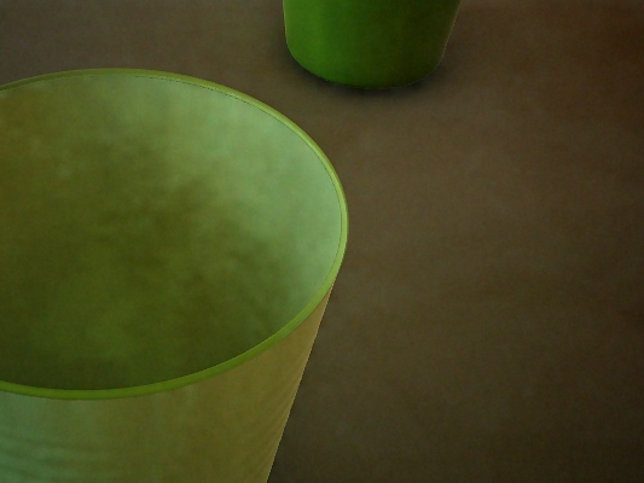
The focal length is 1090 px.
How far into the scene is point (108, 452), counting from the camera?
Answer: About 0.154 meters
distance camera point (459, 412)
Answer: About 0.251 meters
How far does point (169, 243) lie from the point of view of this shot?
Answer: About 0.218 meters
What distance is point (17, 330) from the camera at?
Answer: About 0.216 meters
